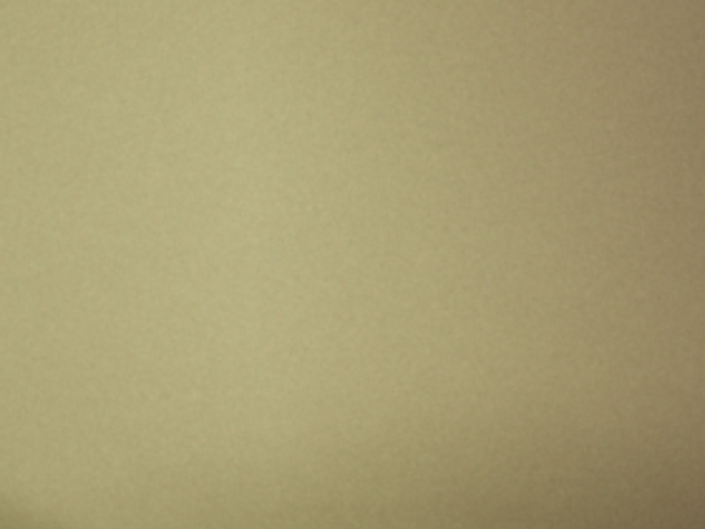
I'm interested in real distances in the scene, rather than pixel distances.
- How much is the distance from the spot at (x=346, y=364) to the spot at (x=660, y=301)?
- About 2.1 centimeters.
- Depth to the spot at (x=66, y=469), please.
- About 12.4 centimeters.
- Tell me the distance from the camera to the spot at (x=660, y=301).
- About 10.9 centimeters.
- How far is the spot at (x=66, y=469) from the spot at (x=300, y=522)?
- About 1.6 centimeters.
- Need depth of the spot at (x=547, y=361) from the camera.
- About 11.3 centimeters.
